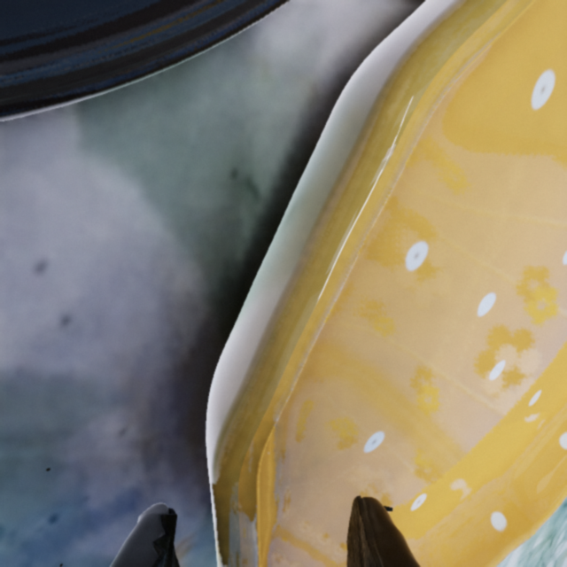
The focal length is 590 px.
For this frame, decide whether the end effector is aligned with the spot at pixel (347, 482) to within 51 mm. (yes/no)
yes
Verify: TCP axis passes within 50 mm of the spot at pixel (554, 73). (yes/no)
no
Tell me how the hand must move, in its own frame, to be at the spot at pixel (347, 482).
19 mm to the right, 18 mm down, 26 mm forward
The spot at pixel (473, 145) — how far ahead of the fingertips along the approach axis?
32 mm
